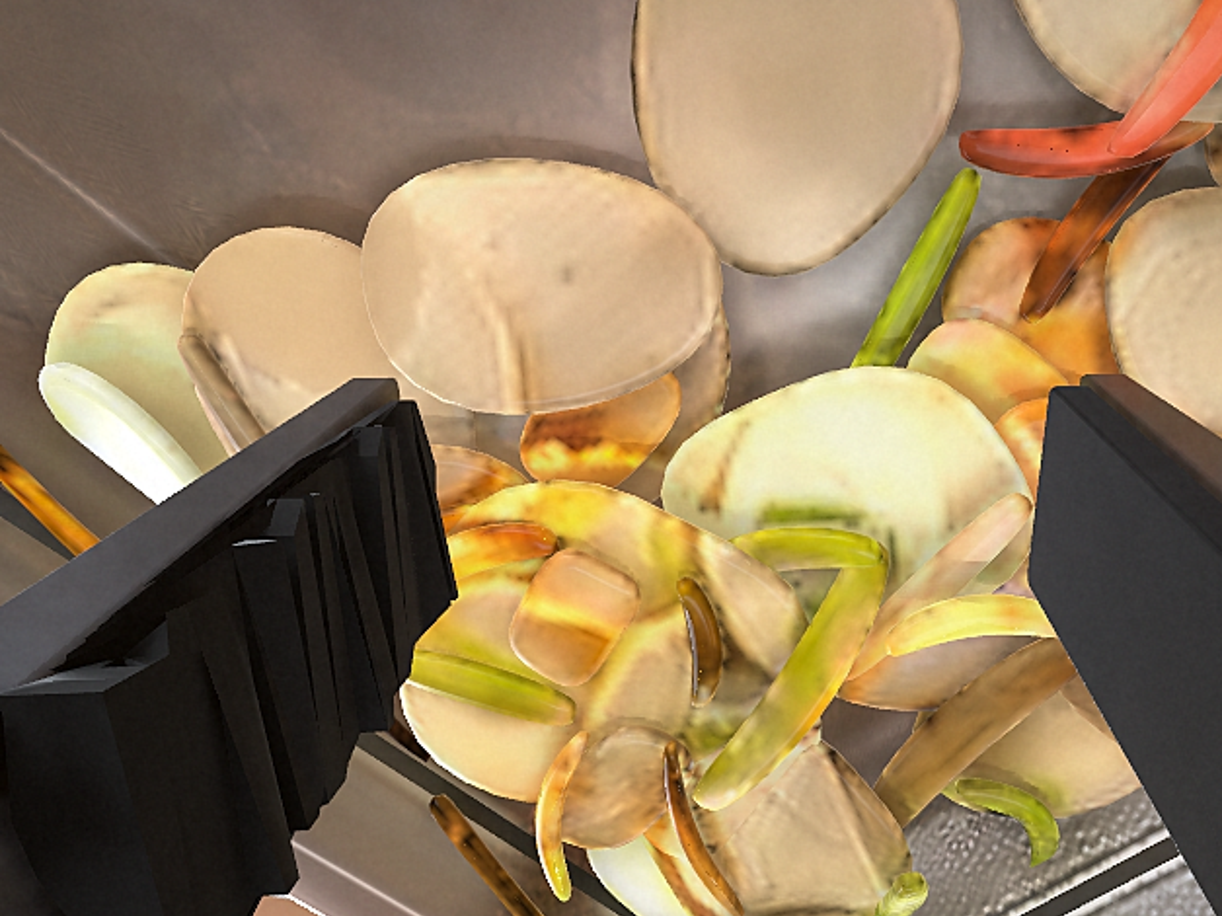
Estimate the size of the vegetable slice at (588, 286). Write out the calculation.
Real size ≈ 4.9 cm
Edge pixels: (362, 286), (723, 286)
Apparent size = 723 − 362 = 361 px
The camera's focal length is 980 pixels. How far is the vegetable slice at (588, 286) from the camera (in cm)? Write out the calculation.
Depth = focal length × real size / apparent size = 980 × 4.9 / 361 = 13.3 cm
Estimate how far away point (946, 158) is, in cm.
13.4
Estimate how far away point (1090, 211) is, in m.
0.130
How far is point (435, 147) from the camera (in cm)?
13.6
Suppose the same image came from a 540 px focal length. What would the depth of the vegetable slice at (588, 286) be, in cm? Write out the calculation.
Depth = focal length × real size / apparent size = 540 × 4.9 / 361 = 7.3 cm
